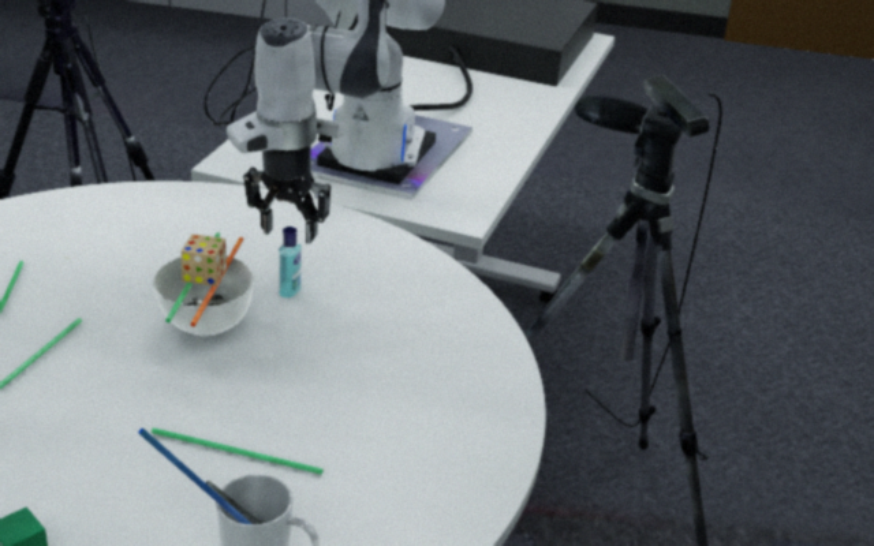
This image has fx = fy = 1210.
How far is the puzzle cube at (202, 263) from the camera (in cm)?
187.9
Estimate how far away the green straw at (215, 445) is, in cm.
170.2
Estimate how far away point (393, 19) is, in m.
2.14
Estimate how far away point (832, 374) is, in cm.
315.3
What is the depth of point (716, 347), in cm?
322.3
